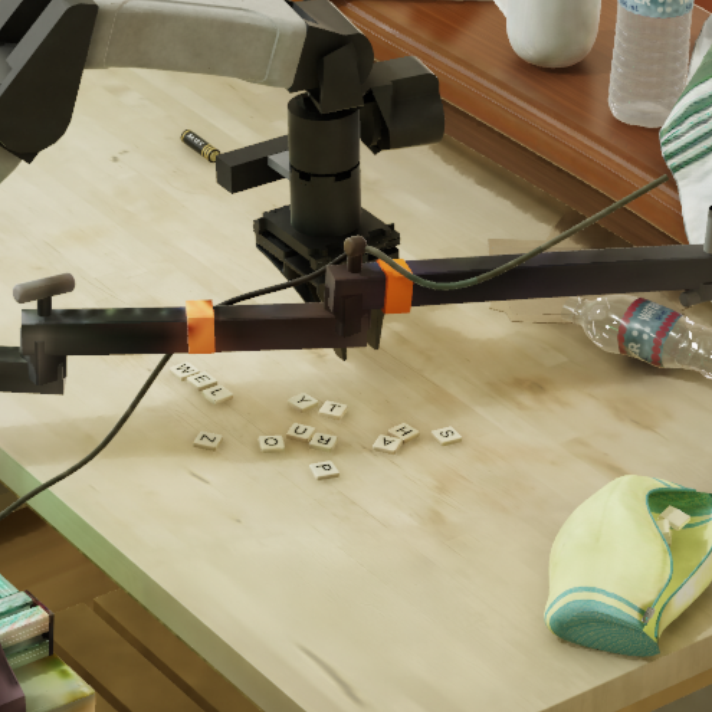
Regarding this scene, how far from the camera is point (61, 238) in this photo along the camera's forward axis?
2.66m

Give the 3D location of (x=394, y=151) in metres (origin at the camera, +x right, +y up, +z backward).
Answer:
(0.037, 0.193, -2.833)

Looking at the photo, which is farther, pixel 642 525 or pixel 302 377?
pixel 302 377

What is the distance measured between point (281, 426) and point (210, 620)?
272 mm

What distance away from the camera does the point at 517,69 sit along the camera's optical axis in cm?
263.3

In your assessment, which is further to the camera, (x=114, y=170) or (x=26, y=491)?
(x=114, y=170)

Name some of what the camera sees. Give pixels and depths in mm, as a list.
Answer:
- white mug (553, 0): 2585 mm
- clear bottle (671, 330): 2483 mm
- yellow pencil case (601, 561): 2177 mm

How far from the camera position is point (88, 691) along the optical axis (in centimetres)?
220.9

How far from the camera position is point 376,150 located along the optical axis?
2.40 meters

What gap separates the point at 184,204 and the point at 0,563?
1.24 m

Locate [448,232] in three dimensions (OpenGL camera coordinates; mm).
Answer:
(83, 111, -2699)

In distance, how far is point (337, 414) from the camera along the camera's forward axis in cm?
241.5

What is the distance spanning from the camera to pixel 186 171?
9.119 feet

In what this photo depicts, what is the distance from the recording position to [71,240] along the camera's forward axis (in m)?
2.66

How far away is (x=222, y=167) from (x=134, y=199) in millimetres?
293

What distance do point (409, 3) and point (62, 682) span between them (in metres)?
0.82

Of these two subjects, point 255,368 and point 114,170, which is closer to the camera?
point 255,368

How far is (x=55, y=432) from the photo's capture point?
2.38 m
